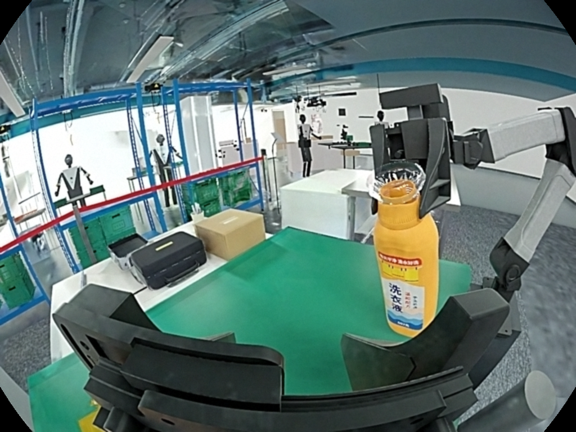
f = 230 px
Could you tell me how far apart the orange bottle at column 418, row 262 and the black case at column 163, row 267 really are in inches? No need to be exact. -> 29 inches
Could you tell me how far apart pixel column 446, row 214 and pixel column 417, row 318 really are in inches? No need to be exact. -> 47 inches
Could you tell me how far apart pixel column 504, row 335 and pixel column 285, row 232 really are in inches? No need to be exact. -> 35 inches
